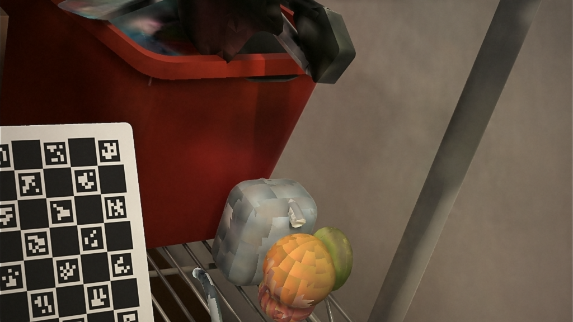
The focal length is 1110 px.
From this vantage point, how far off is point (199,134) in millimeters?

~856 mm

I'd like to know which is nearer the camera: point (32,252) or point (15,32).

Point (32,252)

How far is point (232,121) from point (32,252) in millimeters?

~206 mm

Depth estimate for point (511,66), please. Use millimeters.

~750 mm

